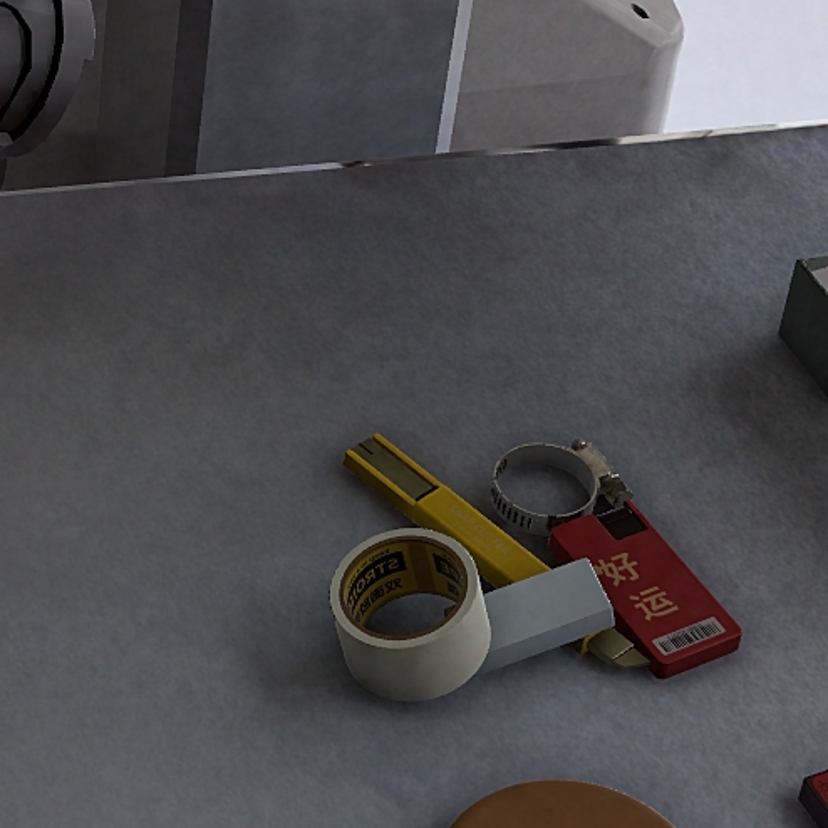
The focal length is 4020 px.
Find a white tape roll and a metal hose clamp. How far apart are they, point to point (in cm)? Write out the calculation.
White tape roll: pixel (396, 570), depth ≈ 131.9 cm
Metal hose clamp: pixel (582, 453), depth ≈ 138.1 cm
Difference in the image plane ≈ 7.8 cm
Depth difference = 138.1 - 131.9 = 6.2 cm
Distance = √(difference in the image plane² + depth difference²) = √(7.8² + 6.2²) = 10.0 cm
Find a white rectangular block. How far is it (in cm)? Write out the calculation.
Location: (587, 609)
Edge pixels: (520, 581), (545, 650)
Span in pixels = √((545 - 520)² + (650 - 581)²) = 73 px
Physical span ≈ 2.5 cm
Depth = focal length · physical span / span in pixels = 4020 · 2.5 / 73 = 137.7 cm
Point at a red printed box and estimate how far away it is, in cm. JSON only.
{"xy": [627, 552], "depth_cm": 135.1}
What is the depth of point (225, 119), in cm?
161.2
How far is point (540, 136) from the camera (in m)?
1.874
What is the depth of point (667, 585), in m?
1.341
